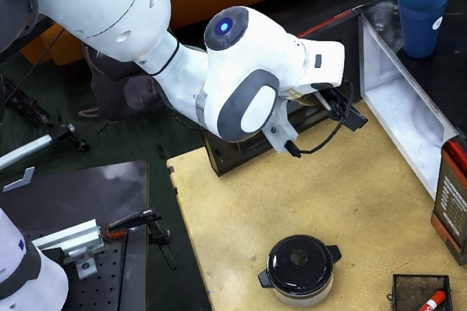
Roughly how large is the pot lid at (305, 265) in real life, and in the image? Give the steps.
Physical size ~ 12.4 cm
Edges: (266, 265), (333, 265)
Apparent size = 333 - 266 = 67 px
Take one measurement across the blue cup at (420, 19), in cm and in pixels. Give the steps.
Physical size ~ 7.1 cm
Edges: (400, 19), (442, 19)
Apparent size = 442 - 400 = 42 px
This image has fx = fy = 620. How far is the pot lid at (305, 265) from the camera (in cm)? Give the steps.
Distance = focal length * physical size / apparent size = 620 * 12.4 / 67 = 114.7 cm
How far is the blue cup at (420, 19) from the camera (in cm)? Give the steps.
Distance = focal length * physical size / apparent size = 620 * 7.1 / 42 = 104.8 cm
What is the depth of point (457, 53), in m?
1.14
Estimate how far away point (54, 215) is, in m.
1.23
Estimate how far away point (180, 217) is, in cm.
219.2
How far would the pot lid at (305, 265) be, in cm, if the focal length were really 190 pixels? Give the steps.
Distance = focal length * physical size / apparent size = 190 * 12.4 / 67 = 35.2 cm
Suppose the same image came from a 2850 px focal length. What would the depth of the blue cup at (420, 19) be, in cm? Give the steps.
Distance = focal length * physical size / apparent size = 2850 * 7.1 / 42 = 481.8 cm
